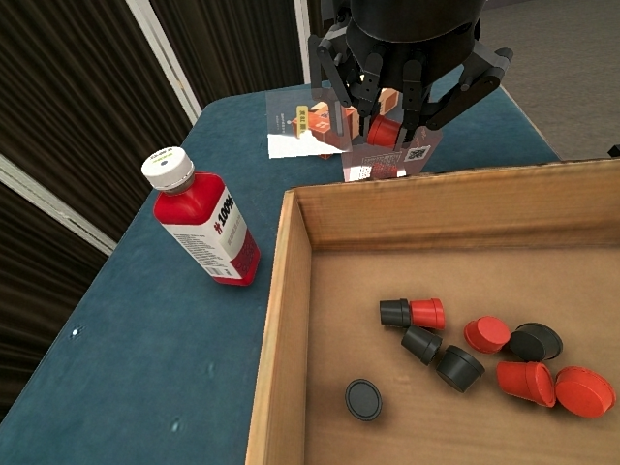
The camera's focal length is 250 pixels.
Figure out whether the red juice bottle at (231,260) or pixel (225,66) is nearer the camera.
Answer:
the red juice bottle at (231,260)
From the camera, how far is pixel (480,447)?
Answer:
about 212 millimeters
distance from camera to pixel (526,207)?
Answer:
about 270 millimeters
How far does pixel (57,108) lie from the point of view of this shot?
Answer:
about 544 millimeters
